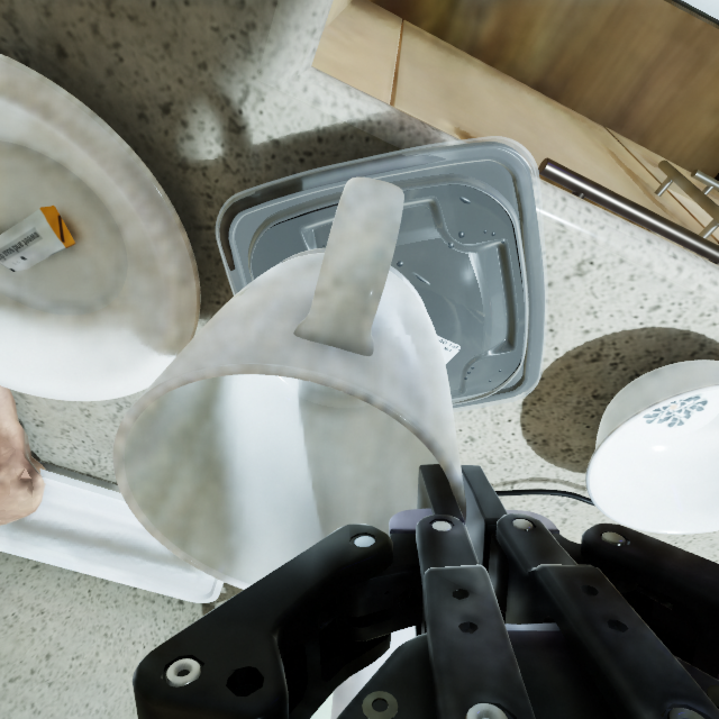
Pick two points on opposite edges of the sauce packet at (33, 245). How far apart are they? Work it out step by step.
Real size ≈ 2.6 cm
Edges: (21, 221), (41, 260)
Apparent size = √((41 − 21)² + (260 − 221)²) = 44 px
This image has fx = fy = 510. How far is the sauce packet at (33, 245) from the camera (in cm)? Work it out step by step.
Depth = focal length × real size ÷ apparent size = 510 × 2.6 ÷ 44 = 30.1 cm
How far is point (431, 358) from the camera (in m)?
0.165
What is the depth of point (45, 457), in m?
0.486
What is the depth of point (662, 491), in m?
0.391
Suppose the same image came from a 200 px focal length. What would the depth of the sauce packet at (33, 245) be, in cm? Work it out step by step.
Depth = focal length × real size ÷ apparent size = 200 × 2.6 ÷ 44 = 11.8 cm
